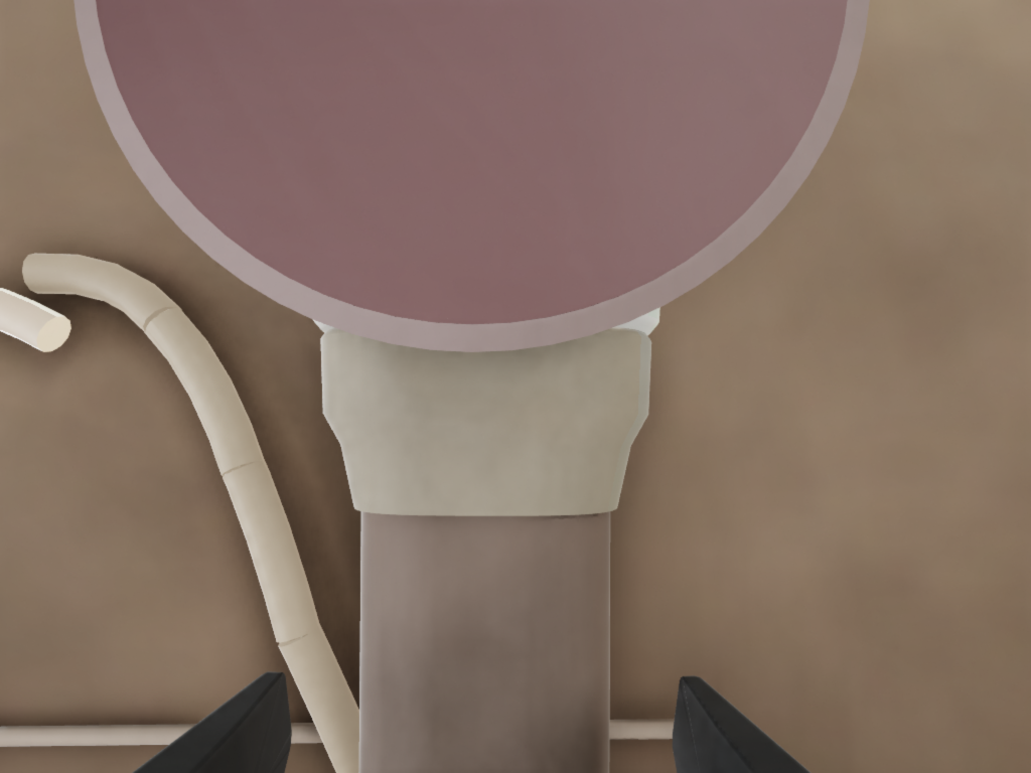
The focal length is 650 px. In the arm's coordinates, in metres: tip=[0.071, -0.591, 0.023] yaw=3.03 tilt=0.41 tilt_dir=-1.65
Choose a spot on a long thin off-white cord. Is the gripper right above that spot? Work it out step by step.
Long thin off-white cord: pixel (32, 738)
Going straight down, the gripper lands at: (485, 679)
Offset right in the image ≈ -0.104 m
Offset up in the image ≈ -0.028 m
Image right, in the arm's axes = (cos(yaw), sin(yaw)) = (cos(3.03), sin(3.03)) = (-0.994, 0.111)
Image up, in the arm's axes = (-sin(yaw), cos(yaw)) = (-0.111, -0.994)
Move = offset right × image right + offset up × image up = -0.104 × (-0.994, 0.111) + (-0.028) × (-0.111, -0.994) = (0.106, 0.016) m
Target = tip + move = (0.071, -0.591) + (0.106, 0.016) = (0.177, -0.575) m
Distance to move = √(0.106² + 0.016²) = 0.107 m
Lined up (within 0.02 m)? 0.107 ≥ 0.02, so no
